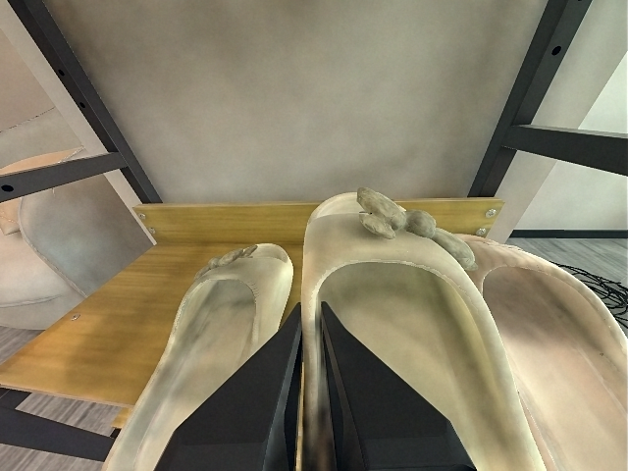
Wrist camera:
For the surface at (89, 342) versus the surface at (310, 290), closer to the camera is the surface at (310, 290).
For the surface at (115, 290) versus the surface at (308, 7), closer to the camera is the surface at (308, 7).
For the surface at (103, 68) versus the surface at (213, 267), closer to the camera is the surface at (213, 267).
